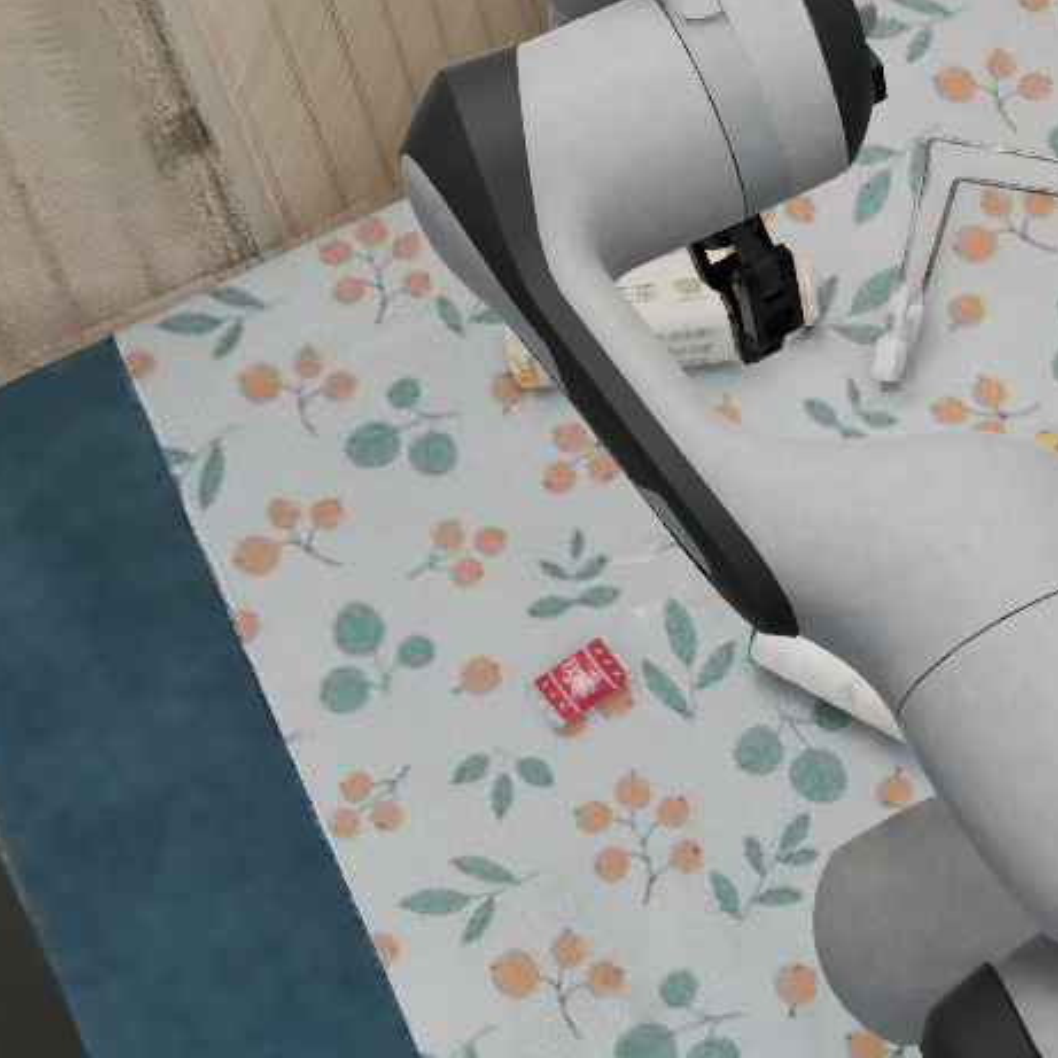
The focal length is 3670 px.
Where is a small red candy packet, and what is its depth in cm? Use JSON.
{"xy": [609, 668], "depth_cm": 212.8}
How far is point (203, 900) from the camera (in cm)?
208.0
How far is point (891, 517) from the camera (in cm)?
129.1
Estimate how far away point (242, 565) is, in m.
2.19
